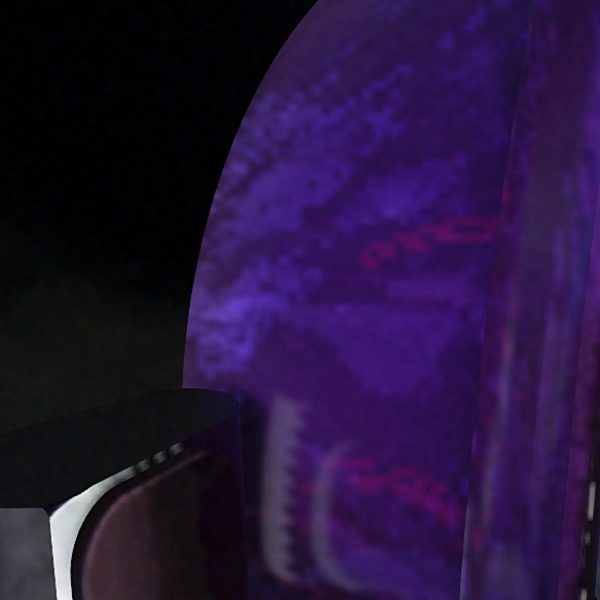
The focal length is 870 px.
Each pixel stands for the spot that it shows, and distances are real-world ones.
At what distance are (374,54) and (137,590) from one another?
3.50 inches

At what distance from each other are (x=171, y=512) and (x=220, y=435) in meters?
0.016

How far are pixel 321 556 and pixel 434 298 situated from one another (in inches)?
1.80

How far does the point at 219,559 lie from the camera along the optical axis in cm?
13.1

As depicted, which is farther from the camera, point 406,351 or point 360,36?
point 360,36

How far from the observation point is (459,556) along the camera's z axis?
10.2cm

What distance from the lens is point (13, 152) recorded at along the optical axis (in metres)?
0.311

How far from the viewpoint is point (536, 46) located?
0.075 metres

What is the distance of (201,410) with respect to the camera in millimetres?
137

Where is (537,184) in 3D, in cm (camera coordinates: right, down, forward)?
(2.0, -1.0, 7.2)

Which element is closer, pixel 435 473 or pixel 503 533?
pixel 503 533

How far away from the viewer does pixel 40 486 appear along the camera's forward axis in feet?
0.365

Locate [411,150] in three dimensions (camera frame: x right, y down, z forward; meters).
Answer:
(0.016, -0.021, 0.121)

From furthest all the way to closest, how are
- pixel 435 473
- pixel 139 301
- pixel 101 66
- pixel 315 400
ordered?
pixel 139 301
pixel 101 66
pixel 315 400
pixel 435 473

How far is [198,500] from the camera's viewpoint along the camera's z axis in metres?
0.125

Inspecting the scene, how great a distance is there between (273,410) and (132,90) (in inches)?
9.58

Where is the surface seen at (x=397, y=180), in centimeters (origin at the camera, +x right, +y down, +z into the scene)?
(1.4, -1.7, 12.2)

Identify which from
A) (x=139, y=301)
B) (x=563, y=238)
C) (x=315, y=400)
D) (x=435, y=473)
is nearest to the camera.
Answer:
(x=563, y=238)

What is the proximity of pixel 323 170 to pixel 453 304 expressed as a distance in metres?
0.043

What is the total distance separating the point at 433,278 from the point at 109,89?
0.263m

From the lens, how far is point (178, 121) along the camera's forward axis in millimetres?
377

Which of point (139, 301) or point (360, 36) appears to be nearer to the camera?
point (360, 36)

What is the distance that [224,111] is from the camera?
0.401 m
